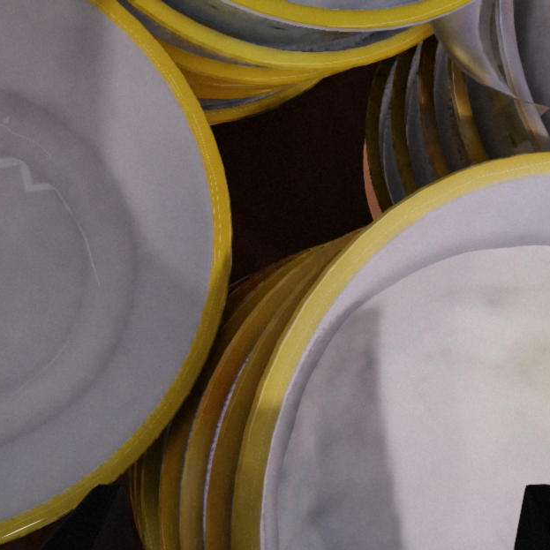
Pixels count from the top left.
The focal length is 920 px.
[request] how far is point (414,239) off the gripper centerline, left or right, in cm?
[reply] right: 1.5
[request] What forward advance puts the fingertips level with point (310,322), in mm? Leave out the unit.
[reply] 32
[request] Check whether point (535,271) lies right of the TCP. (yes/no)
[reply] yes
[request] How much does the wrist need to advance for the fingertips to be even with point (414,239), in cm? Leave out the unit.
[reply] 5.5
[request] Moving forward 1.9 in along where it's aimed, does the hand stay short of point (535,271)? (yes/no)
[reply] yes
